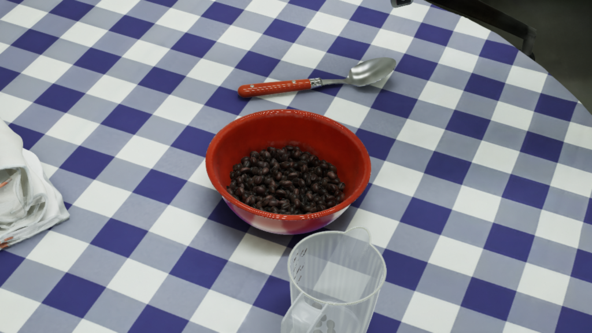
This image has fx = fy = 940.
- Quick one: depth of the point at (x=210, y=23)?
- 1198 mm.
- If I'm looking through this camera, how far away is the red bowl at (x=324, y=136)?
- 984 mm.
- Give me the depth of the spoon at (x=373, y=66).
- 1130 mm.
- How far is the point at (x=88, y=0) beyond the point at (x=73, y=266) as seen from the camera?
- 339 mm.
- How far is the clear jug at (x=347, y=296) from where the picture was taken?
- 858 mm.
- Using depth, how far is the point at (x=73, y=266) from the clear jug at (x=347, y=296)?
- 259 mm.
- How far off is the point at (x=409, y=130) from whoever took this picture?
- 1061 mm.
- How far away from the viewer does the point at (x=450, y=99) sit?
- 1109 mm.
